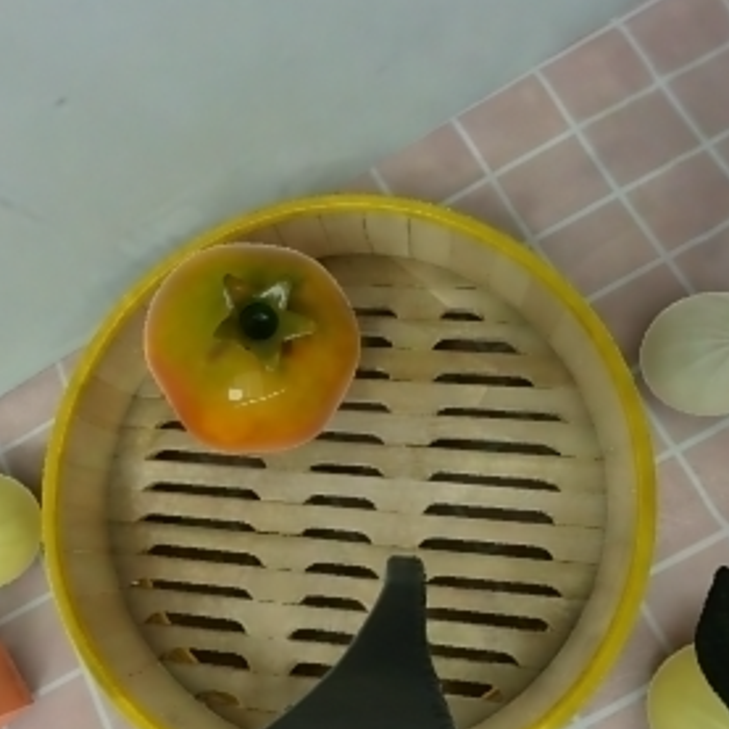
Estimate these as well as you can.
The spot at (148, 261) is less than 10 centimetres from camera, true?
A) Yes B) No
B
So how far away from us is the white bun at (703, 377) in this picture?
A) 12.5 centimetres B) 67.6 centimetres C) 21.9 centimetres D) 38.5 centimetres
C
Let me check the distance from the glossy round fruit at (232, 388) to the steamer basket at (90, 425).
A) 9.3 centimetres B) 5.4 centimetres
A
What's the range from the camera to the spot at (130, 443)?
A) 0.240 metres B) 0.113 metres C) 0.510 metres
A
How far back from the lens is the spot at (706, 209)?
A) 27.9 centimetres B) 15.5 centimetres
A
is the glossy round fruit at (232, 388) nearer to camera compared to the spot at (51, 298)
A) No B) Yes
B
